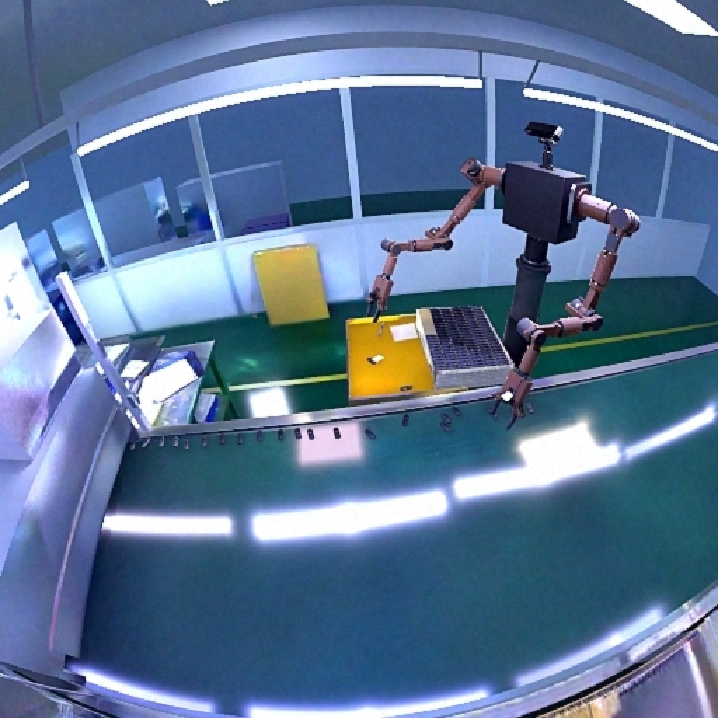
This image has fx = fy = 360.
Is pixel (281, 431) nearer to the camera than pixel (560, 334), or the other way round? Pixel (560, 334).
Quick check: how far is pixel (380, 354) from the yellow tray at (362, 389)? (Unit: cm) 25 centimeters.
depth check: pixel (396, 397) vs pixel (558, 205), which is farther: Pixel (396, 397).
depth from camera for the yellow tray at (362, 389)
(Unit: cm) 156 centimeters.
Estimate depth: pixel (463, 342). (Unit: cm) 158 centimeters.
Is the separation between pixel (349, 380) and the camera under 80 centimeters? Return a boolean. False
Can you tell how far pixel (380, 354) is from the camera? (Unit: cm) 174 centimeters.
